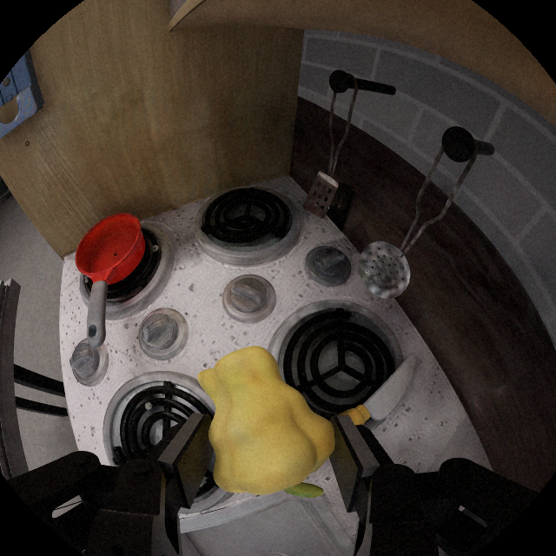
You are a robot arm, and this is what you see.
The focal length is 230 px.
> How far must you still advance to be level with the round metal strainer ladle at (365, 277) in mm? Just the number.
99
> How far is the stove knob at (87, 363) beyond where the jaws currently end, along the gripper axis in mm? Just the number.
90
> What lateral correction lines the TCP up with the knife at (376, 404) in mm?
right: 83
> how far to the slotted spatula at (314, 209) from gripper tips in each direction
I need it in mm.
right: 38, up: 143, forward: 131
> Starting from the current fingertip position, how should the arm move in the gripper frame to reach the red pan at (102, 272) in mm?
left: 168, up: 79, forward: 98
> Tell me which way, left or right, the TCP should go for the stove knob at (87, 363).
left
> aligned with the round metal strainer ladle at (365, 277) within 48 mm?
No.
